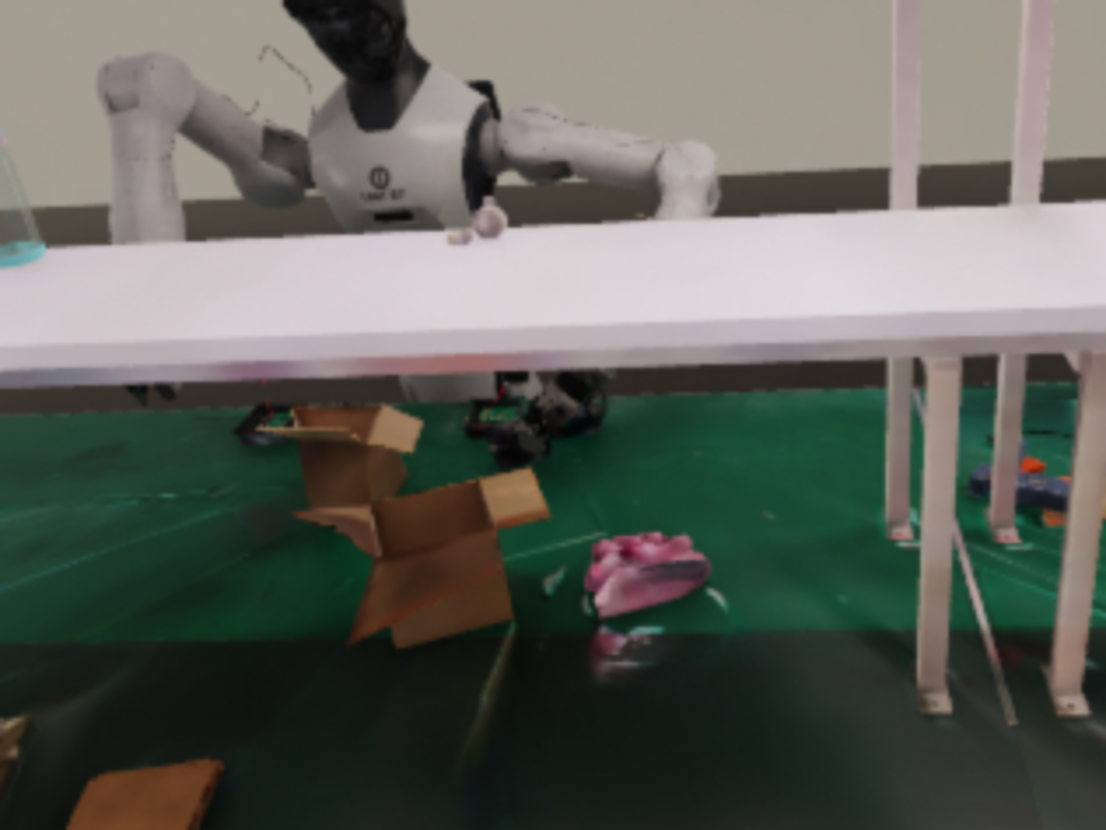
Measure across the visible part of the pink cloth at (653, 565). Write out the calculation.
True size ≈ 15.8 cm
Edges: (584, 584), (700, 553)
Apparent size = √((700 − 584)² + (584 − 553)²) = 120 px
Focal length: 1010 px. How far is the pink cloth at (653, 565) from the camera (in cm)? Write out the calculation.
Distance = focal length × true size ÷ apparent size = 1010 × 15.8 ÷ 120 = 133.0 cm
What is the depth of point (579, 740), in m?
1.117
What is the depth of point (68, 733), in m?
1.176
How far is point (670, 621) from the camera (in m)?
1.288
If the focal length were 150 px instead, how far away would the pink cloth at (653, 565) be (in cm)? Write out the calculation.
Distance = focal length × true size ÷ apparent size = 150 × 15.8 ÷ 120 = 19.8 cm
